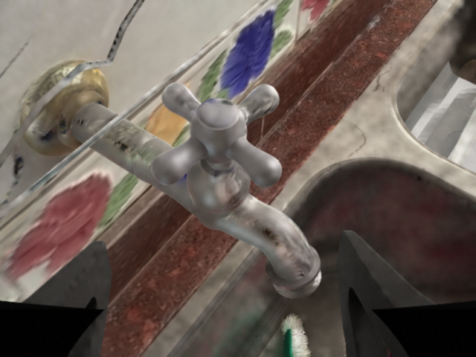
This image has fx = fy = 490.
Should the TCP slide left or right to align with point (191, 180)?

Left for point (191, 180).

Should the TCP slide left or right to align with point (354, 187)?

Right for point (354, 187).

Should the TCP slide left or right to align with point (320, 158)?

Right for point (320, 158).

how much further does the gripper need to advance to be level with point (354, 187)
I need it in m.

Looks like 0.336 m.

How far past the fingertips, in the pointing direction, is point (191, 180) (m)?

0.074 m in the pointing direction.

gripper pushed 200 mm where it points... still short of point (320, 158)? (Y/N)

Y.

